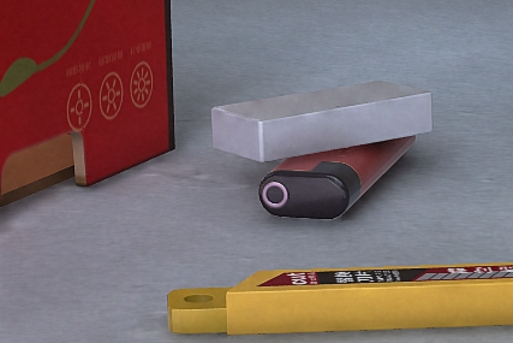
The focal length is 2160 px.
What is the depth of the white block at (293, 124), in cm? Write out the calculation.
True size ≈ 5.5 cm
Edge pixels: (212, 138), (432, 103)
Size in pixels = √((432 - 212)² + (138 - 103)²) = 223 px
Distance = focal length · true size / size in pixels = 2160 · 5.5 / 223 = 53.3 cm
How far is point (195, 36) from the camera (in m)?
0.761
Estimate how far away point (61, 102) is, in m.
0.524
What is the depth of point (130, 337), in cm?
42.1
